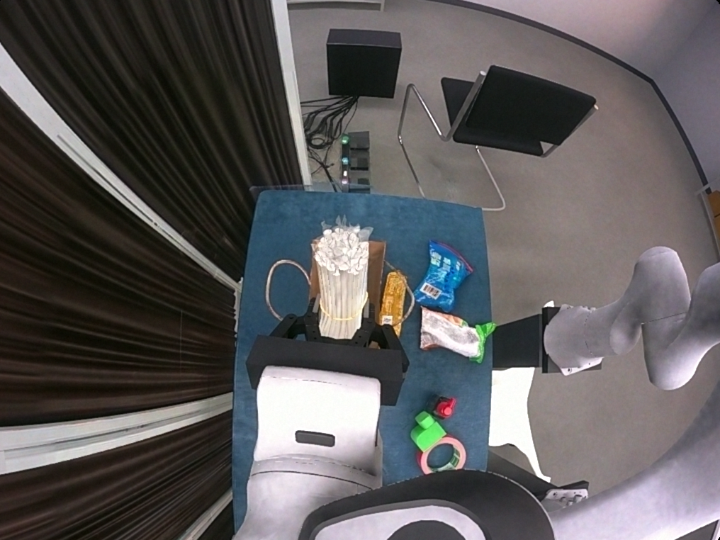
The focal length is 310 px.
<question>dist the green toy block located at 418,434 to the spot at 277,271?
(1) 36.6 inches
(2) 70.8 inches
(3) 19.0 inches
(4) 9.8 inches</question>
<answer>3</answer>
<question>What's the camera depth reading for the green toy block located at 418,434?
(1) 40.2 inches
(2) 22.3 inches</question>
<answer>2</answer>
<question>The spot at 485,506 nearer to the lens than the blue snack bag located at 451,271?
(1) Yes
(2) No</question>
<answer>1</answer>
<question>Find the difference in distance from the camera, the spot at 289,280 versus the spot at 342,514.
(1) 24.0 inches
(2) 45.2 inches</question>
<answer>1</answer>
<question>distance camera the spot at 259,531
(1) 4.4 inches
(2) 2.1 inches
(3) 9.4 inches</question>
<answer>1</answer>
